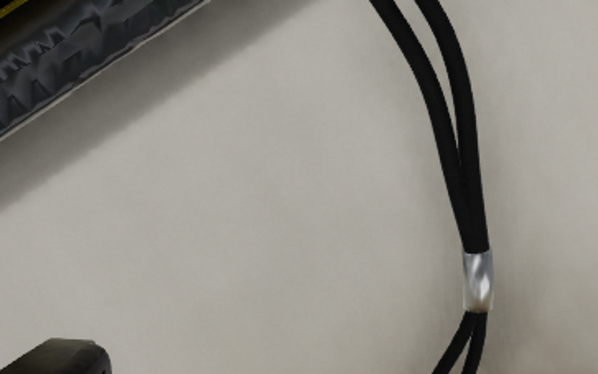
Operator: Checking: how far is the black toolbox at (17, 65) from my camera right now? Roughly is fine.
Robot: ~17 cm
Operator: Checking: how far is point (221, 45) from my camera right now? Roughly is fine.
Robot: ~19 cm
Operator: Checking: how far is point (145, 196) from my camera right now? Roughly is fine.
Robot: ~19 cm
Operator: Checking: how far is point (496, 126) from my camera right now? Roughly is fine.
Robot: ~19 cm
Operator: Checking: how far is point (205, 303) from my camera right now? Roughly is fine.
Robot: ~19 cm
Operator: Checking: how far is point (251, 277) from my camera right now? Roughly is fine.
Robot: ~19 cm
